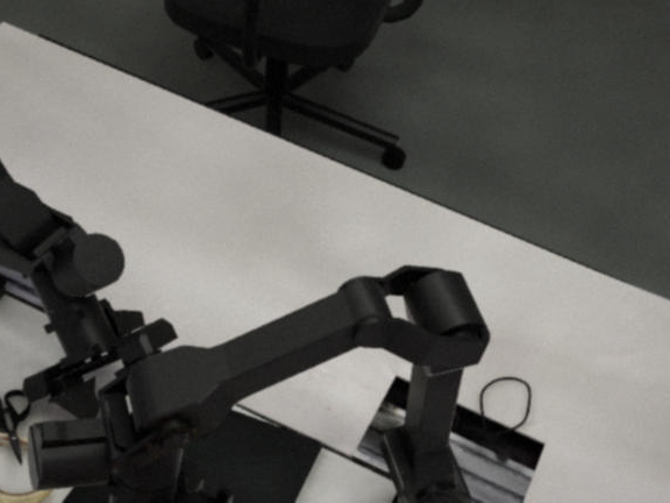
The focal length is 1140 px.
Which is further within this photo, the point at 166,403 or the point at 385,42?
the point at 385,42

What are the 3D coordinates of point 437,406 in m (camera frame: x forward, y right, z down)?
(1.072, 0.097, 0.147)

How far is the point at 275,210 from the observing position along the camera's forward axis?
158.2 cm

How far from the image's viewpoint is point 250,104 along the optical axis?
2677 mm

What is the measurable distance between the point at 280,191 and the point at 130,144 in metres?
0.228

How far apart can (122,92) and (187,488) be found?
785 millimetres

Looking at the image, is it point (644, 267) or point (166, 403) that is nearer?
point (166, 403)

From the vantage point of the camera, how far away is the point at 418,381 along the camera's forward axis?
1.065m

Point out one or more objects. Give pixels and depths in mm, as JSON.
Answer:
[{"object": "black scissors", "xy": [14, 418], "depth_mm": 1304}]

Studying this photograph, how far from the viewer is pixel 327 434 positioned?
1.353m

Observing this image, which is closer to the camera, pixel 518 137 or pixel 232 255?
pixel 232 255

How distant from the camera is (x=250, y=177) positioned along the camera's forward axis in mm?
1618

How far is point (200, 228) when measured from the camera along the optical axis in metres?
1.544

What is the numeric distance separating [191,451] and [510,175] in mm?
1657

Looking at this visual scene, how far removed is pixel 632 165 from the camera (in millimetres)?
2850

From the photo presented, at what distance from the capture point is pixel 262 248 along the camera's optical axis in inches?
60.36

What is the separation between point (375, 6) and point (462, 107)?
619 mm

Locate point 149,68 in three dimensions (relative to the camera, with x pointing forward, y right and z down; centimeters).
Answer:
(288.8, -46.9, -46.4)
